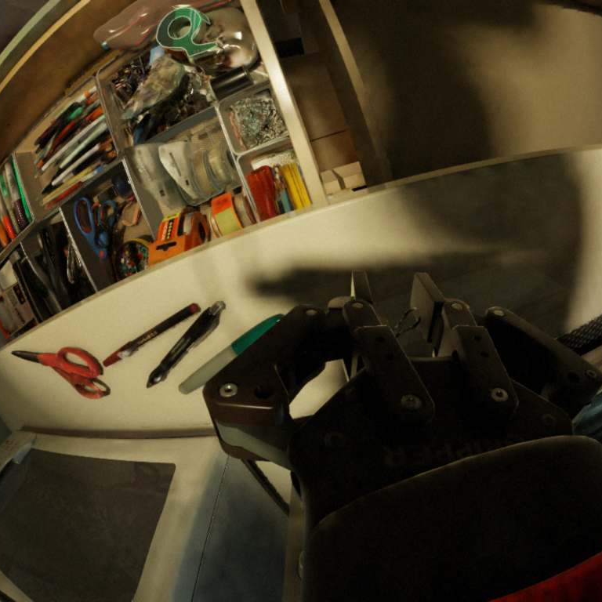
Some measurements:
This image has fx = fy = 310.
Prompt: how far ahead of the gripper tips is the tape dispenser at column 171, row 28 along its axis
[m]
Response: Approx. 0.204 m.

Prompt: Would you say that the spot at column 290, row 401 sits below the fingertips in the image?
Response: Yes.

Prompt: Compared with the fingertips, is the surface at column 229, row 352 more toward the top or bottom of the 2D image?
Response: Bottom.

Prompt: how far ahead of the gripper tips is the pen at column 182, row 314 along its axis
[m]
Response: Approx. 0.053 m.

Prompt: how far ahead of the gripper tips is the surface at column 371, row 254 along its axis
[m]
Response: Approx. 0.068 m.

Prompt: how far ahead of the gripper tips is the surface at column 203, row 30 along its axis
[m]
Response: Approx. 0.214 m.

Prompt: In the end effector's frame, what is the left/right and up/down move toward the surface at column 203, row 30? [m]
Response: 0.183 m left; 0.241 m up.

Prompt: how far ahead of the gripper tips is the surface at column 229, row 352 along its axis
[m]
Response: Approx. 0.046 m.

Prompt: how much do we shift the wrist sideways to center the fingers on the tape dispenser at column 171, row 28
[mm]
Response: 222 mm left.

